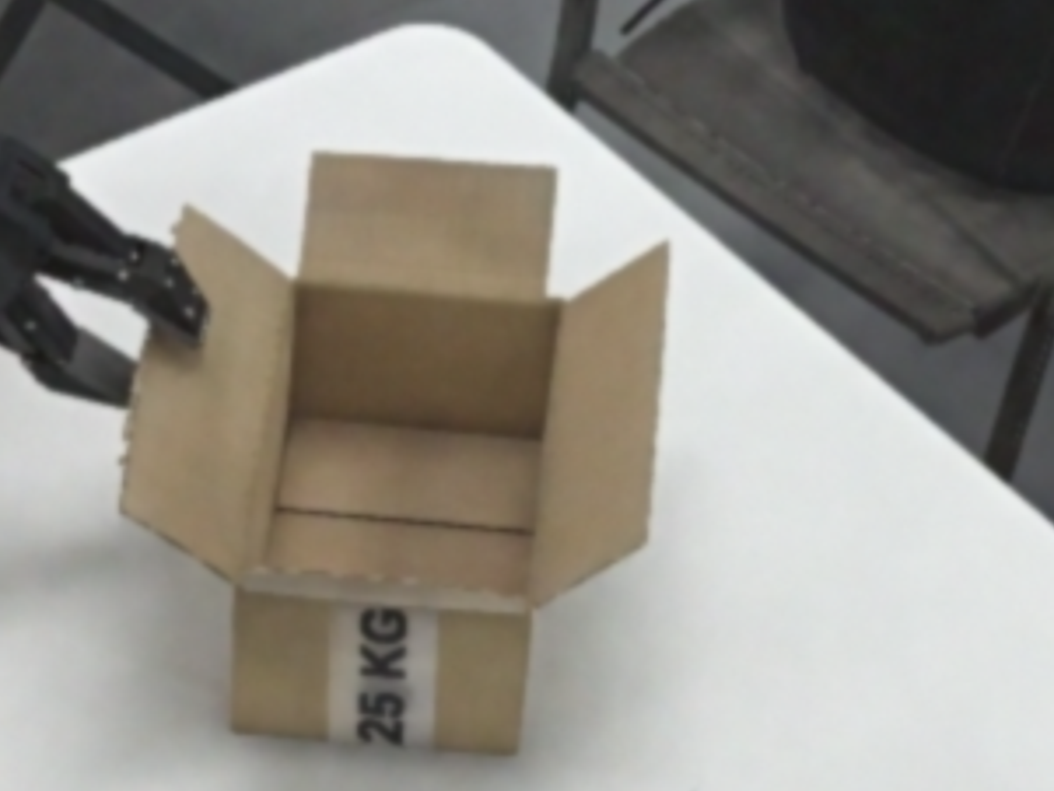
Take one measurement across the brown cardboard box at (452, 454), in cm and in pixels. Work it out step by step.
Real span: about 24.4 cm
Edge pixels: (123, 428), (654, 470)
Span in the image = sqrt((654 - 123)^2 + (470 - 428)^2) = 533 px
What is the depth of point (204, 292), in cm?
160.4
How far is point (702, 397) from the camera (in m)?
1.79
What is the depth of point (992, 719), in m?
1.65
